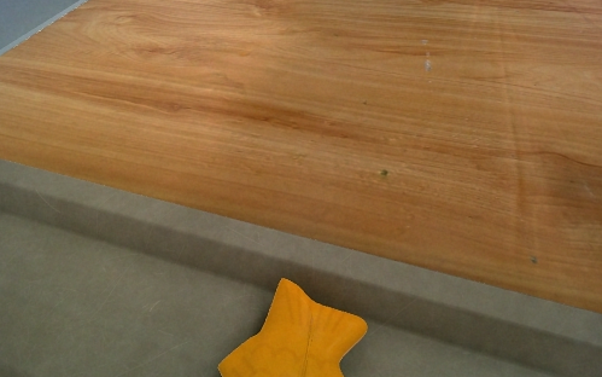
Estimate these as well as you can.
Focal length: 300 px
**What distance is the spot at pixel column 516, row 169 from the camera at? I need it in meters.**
roughly 0.145 m

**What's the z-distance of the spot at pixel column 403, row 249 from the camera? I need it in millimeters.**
roughly 120 mm

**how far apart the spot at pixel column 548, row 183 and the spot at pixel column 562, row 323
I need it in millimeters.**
roughly 74 mm

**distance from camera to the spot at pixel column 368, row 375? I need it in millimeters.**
roughly 93 mm

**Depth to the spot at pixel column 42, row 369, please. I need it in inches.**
roughly 3.6 in

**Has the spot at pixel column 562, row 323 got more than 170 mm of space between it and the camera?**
no

